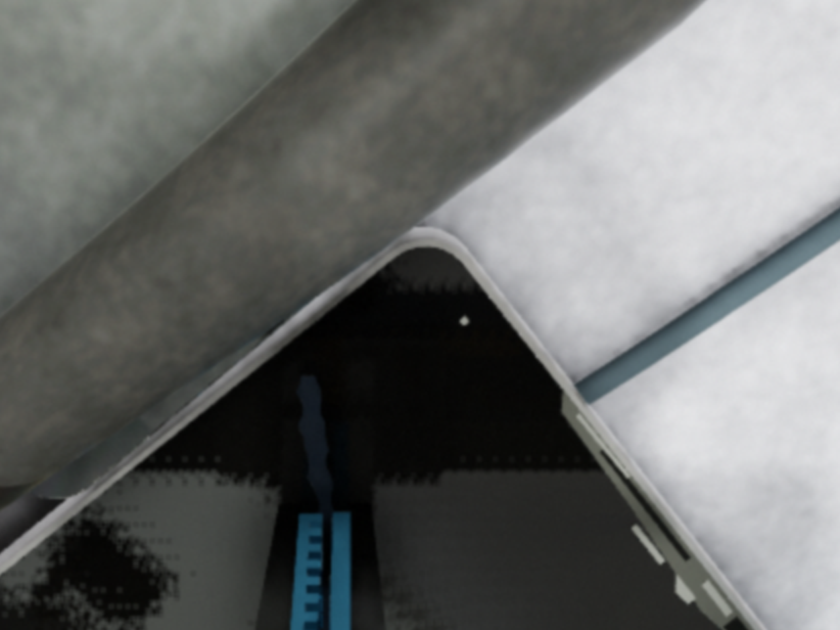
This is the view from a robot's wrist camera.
Q1. What's the distance between the gripper's fingertips and the thin blue-grey rod seen at 806,250? Give it in inches.
A1. 3.6 in

